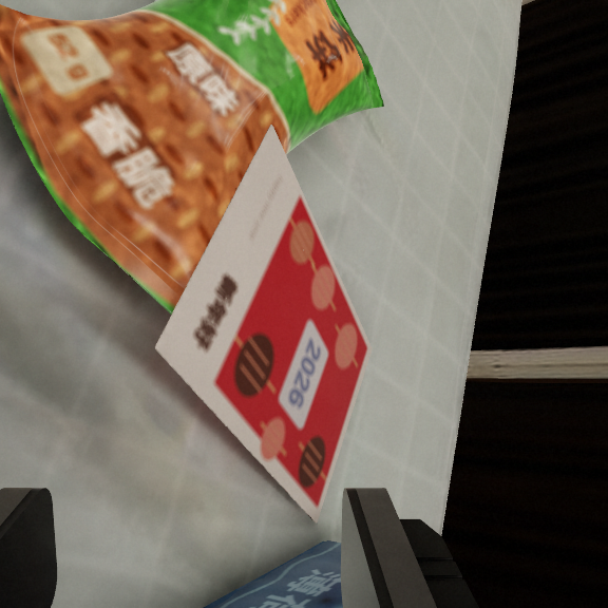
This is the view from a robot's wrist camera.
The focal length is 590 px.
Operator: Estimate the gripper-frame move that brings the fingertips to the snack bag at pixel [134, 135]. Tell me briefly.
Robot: Go 2.6 cm left, 7.5 cm up and 8.3 cm forward.
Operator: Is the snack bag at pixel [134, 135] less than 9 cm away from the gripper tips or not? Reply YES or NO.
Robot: NO
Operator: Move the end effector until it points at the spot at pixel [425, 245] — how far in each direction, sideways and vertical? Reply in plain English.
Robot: 10.7 cm right and 2.8 cm up to line up with the spot at pixel [425, 245].
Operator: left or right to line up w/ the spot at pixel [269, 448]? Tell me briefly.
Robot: My answer: right.
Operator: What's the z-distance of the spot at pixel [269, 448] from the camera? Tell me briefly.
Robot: Looks like 21.8 cm.
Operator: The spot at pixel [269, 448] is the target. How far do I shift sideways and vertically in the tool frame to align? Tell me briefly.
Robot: The gripper should go 1.2 cm right and 3.3 cm down.
